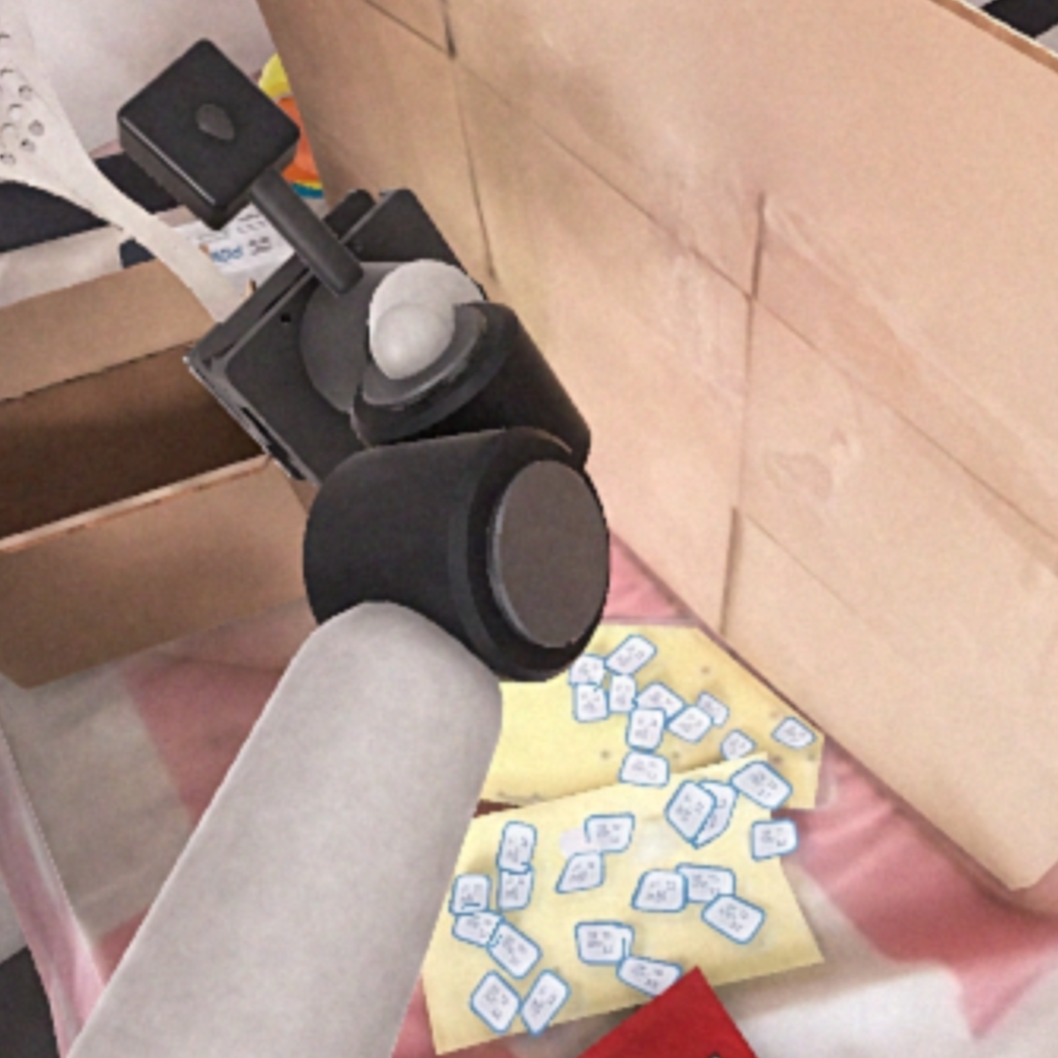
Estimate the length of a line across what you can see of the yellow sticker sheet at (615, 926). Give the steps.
Actual size ≈ 11.5 cm
Edge pixels: (585, 793), (633, 1003)
Size in pixels = √((633 − 585)² + (1003 − 793)²) = 215 px
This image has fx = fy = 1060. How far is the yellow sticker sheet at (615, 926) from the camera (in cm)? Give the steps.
Distance = focal length × actual size / size in pixels = 1060 × 11.5 / 215 = 56.7 cm
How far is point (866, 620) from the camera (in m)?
0.494
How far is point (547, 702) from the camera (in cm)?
64.1
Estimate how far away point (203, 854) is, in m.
0.219
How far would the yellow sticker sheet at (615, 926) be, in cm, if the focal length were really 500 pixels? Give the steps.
Distance = focal length × actual size / size in pixels = 500 × 11.5 / 215 = 26.7 cm
